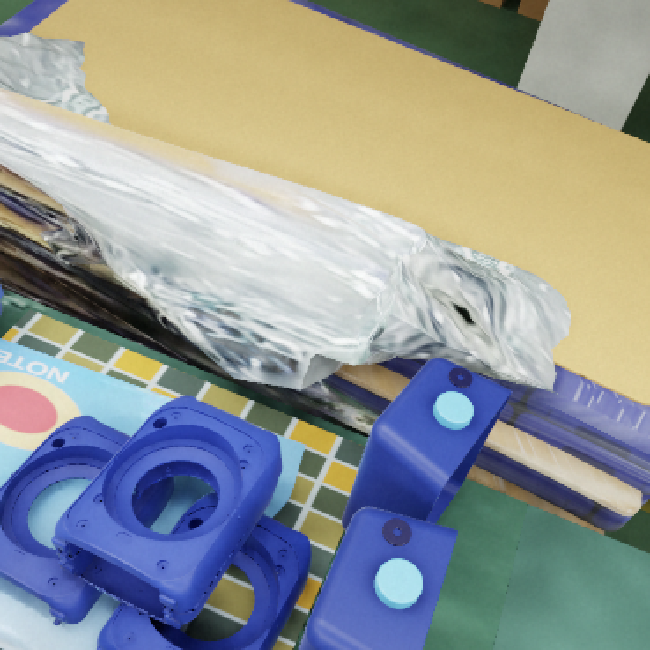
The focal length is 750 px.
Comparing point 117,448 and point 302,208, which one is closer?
point 117,448

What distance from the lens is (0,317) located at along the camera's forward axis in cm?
110.9

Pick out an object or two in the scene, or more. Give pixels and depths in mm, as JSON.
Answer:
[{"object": "checkered booklet", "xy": [316, 509], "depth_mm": 963}, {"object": "loose stretch film", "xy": [296, 321], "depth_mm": 994}]

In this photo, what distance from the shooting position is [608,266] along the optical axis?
1.126 metres

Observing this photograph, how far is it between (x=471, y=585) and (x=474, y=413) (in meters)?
0.263

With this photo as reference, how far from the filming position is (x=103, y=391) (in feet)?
3.411

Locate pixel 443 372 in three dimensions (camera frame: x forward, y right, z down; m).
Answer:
(0.837, 0.133, 0.054)

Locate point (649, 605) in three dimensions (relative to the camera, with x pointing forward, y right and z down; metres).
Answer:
(0.937, 0.421, 0.364)

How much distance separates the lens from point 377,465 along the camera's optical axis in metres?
0.802

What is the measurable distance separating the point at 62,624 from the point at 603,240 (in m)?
0.928

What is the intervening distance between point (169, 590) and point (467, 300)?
0.501 meters

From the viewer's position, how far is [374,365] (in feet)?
3.471

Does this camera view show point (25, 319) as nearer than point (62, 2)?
Yes

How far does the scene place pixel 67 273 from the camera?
1338 millimetres

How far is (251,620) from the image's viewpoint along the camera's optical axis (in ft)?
2.761

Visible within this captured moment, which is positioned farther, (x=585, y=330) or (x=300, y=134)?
(x=300, y=134)

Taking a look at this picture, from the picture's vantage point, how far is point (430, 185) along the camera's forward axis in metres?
1.197

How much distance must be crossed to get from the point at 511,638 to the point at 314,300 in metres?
0.495
